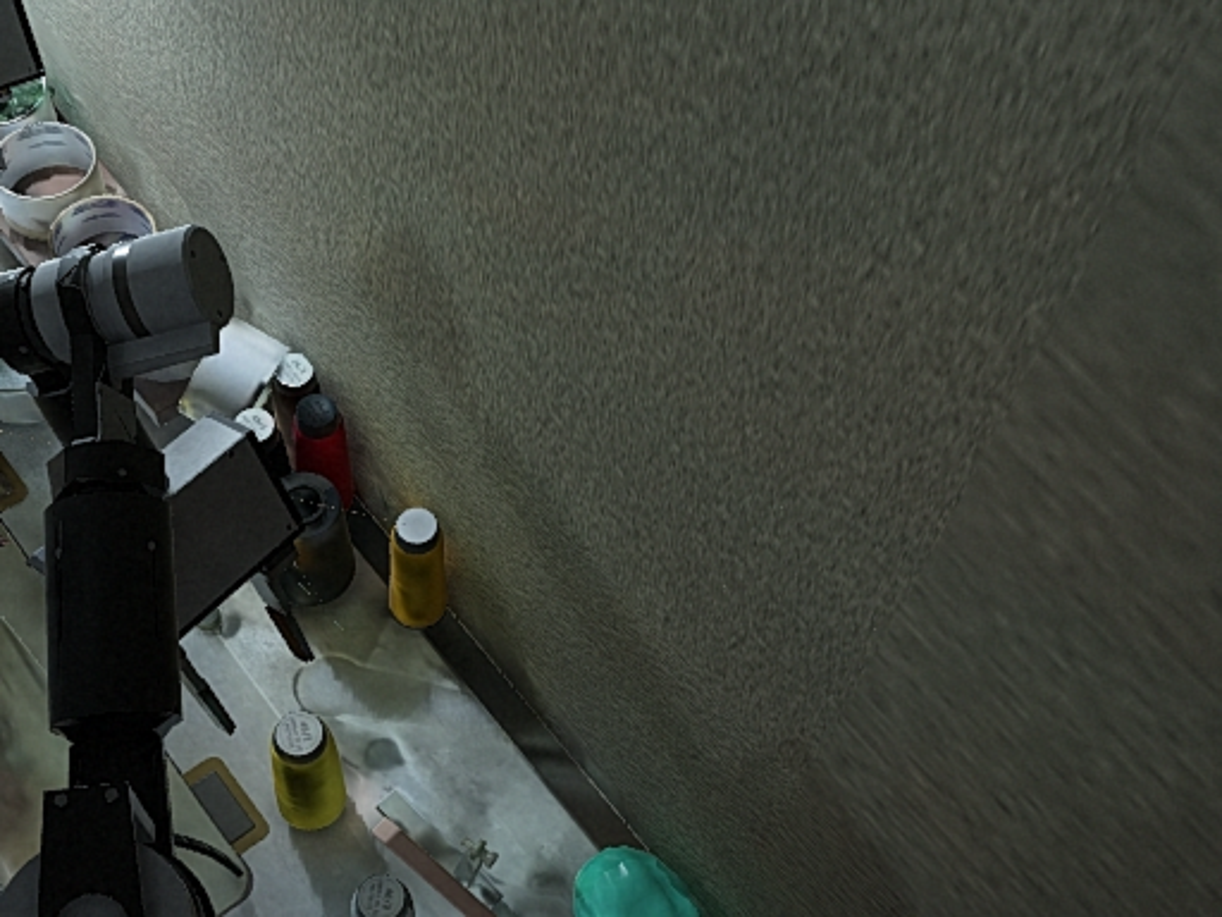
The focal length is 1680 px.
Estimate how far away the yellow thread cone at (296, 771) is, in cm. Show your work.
Real size ≈ 4.6 cm
Edge pixels: (272, 777), (340, 763)
Apparent size = sqrt((340 - 272)^2 + (777 - 763)^2) = 69 px
Depth = focal length * real size / apparent size = 1680 * 4.6 / 69 = 112.0 cm
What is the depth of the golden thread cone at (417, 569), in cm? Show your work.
Real size ≈ 3.7 cm
Edge pixels: (391, 569), (443, 569)
Apparent size = 443 - 391 = 52 px
Depth = focal length * real size / apparent size = 1680 * 3.7 / 52 = 119.5 cm
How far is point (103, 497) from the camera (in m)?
0.820
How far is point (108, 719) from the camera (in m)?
0.802
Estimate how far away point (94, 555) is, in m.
0.810
